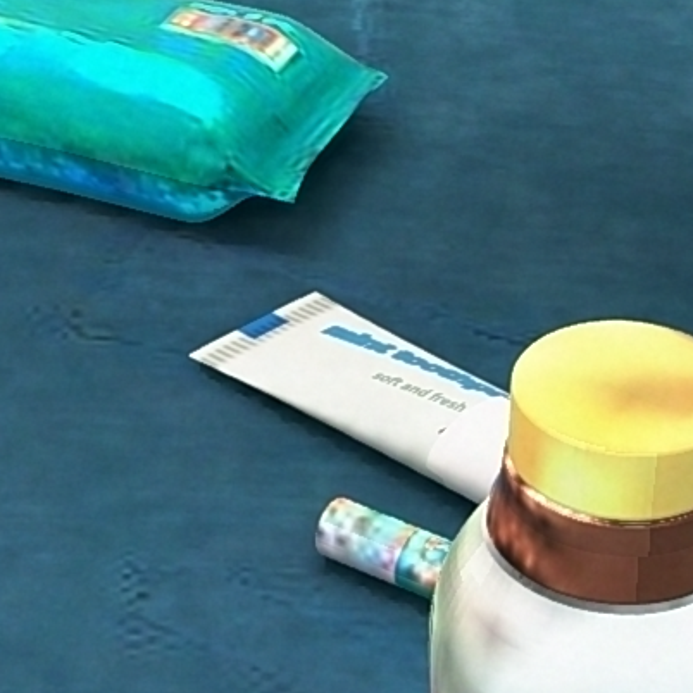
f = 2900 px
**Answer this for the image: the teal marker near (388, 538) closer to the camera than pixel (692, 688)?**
nope

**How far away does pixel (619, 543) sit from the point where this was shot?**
around 49.5 cm

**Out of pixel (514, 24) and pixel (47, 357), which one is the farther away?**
pixel (514, 24)

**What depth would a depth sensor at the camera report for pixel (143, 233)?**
around 93.6 cm

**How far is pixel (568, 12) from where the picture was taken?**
around 107.4 cm

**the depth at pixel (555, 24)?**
around 106.6 cm

